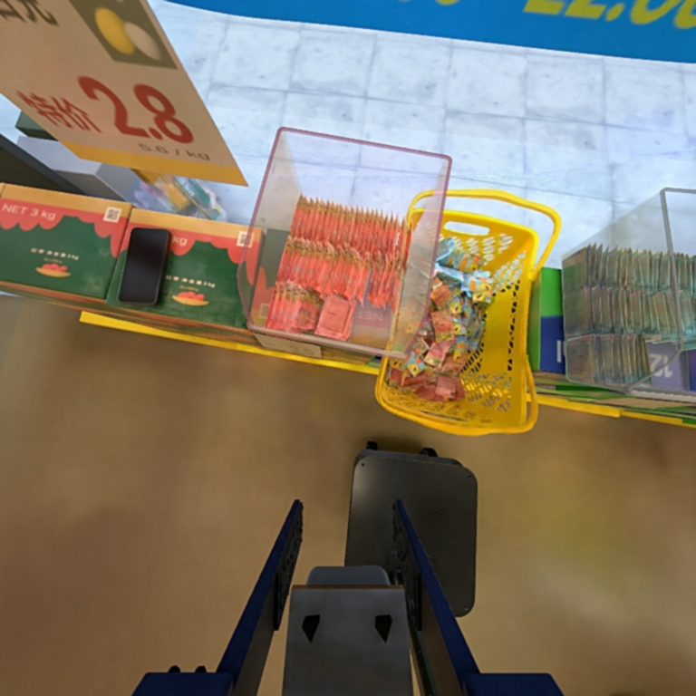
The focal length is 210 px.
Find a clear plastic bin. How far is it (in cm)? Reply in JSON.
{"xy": [359, 174], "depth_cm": 34.5}
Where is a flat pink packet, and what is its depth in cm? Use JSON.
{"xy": [332, 310], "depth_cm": 39.5}
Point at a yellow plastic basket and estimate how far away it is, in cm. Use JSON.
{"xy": [522, 239], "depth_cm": 50.1}
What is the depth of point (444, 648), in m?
0.07
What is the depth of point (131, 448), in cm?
125.4
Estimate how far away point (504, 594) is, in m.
1.15
